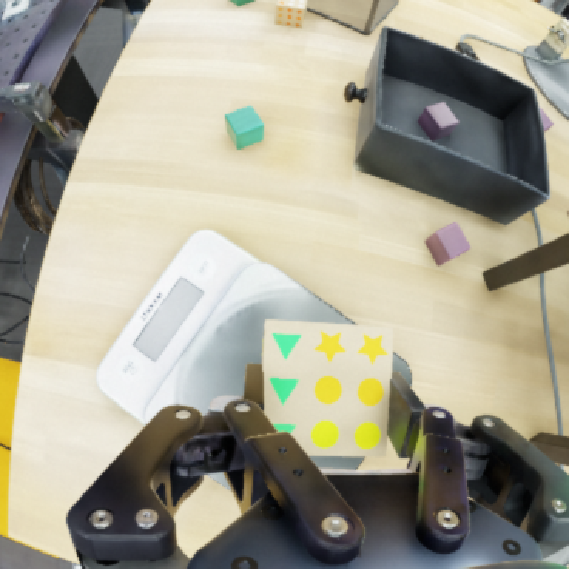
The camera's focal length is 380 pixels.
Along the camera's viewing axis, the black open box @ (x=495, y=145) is 342 mm out.
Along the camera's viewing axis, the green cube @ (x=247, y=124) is 301 mm out.
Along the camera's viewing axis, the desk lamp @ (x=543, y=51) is 392 mm out.
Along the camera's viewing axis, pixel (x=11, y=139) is 269 mm out.
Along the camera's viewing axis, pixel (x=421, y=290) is 308 mm out.
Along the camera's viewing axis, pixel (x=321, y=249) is 308 mm out.
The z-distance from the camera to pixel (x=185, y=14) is 366 mm.
